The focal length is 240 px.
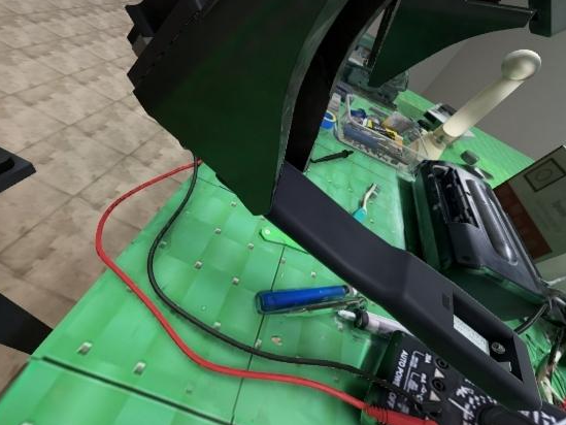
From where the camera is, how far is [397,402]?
19.0cm

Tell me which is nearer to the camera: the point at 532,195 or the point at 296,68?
the point at 296,68

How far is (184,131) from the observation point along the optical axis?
0.101m

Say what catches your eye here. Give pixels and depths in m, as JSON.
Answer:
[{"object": "clear plastic parts box", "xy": [404, 160], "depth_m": 0.476}, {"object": "cream cylindrical column", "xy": [512, 63], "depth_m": 0.380}, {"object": "black radio", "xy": [464, 204], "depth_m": 0.373}, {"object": "black remote control", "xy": [348, 244], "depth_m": 0.150}]

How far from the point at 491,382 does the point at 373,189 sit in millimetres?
293

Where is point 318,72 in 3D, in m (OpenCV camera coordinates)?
(0.018, -0.075, 0.128)

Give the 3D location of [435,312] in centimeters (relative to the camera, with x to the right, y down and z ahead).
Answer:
(8.4, 5.5, 13.9)

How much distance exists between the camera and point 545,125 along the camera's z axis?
1118mm

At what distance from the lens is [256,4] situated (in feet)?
0.190

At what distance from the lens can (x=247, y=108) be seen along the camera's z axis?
0.084 meters

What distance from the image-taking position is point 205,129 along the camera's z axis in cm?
9.7

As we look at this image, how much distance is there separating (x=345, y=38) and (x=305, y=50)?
0.217ft

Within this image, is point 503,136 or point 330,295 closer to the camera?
point 330,295

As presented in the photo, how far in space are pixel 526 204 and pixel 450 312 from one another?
0.507 m

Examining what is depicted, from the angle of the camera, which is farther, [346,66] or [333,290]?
[346,66]

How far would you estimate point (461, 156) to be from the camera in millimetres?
683

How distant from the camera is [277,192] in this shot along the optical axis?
143 millimetres
